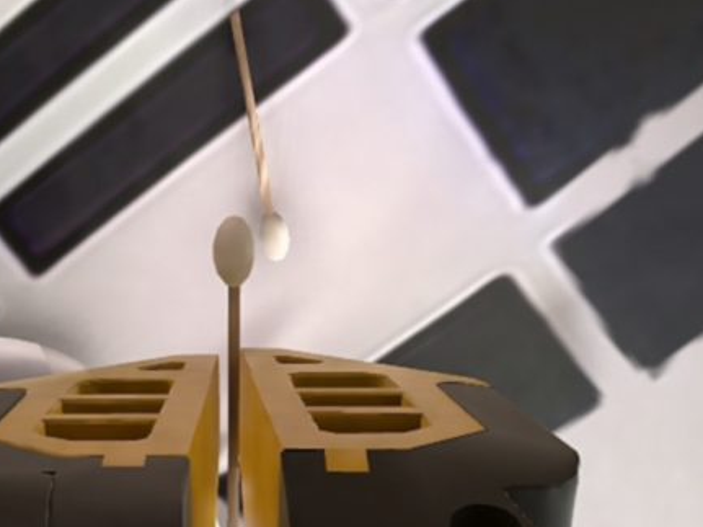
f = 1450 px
Range to the small bud stem @ 234,268? Answer: 0.171 m.
What depth would a depth sensor at the camera report for point 315,376? Answer: 0.164 m.
Estimate depth: point 372,459. Answer: 0.123 m.
